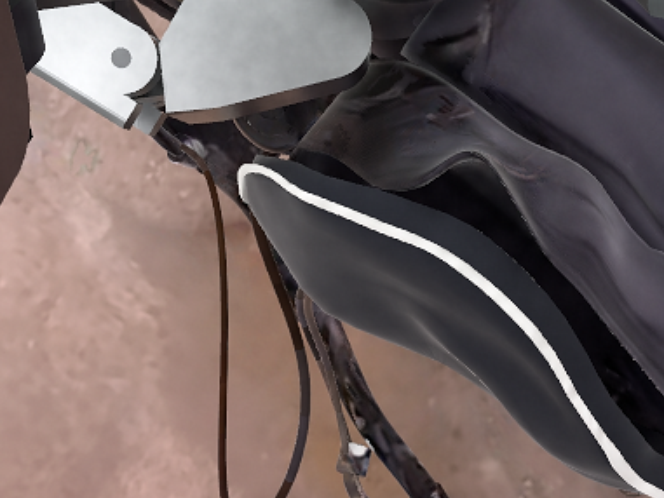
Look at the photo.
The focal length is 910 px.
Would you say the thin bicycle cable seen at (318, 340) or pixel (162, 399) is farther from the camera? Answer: Pixel (162, 399)
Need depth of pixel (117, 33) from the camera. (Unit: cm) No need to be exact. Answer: 22 centimeters
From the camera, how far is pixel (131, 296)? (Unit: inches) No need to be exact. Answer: 46 inches
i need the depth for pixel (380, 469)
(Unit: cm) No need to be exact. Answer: 102 centimeters
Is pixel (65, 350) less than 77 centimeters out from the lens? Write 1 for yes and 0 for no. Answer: 0
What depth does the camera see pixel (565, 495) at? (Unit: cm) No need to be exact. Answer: 96 centimeters
